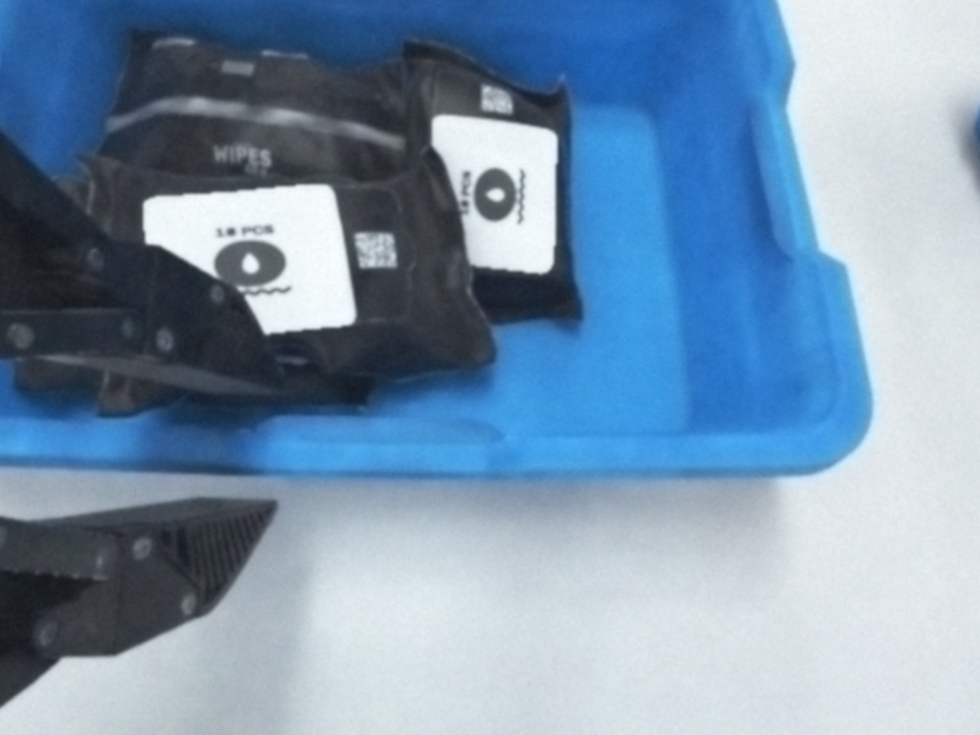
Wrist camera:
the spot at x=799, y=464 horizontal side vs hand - Right
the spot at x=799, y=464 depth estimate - 18.3 cm
